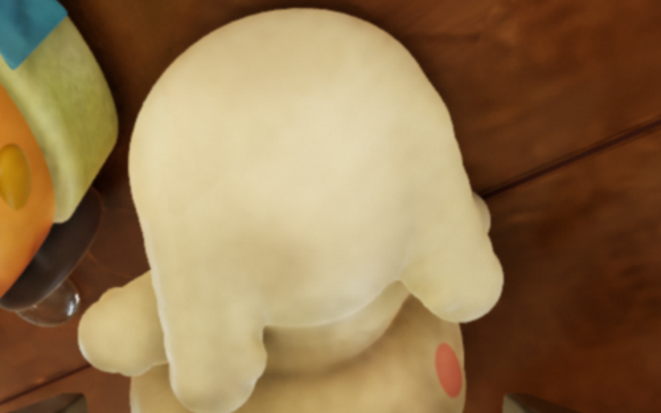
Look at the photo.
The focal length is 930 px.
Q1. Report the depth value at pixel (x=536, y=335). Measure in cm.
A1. 18.6 centimetres

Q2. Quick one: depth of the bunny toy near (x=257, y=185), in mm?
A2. 116 millimetres

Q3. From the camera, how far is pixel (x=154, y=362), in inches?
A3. 5.7 inches

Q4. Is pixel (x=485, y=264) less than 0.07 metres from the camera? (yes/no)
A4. no

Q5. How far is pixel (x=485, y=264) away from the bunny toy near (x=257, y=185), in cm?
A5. 4.1 centimetres

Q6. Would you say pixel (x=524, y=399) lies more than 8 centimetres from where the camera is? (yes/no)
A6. yes

